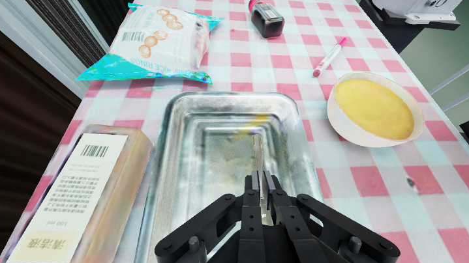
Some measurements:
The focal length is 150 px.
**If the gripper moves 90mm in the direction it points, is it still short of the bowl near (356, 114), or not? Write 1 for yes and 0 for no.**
0

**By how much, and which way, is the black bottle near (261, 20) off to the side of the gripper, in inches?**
Should be 0.7in to the right.

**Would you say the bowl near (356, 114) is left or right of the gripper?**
Should be right.

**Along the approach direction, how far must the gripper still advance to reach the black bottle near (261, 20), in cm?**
24.3cm ahead.

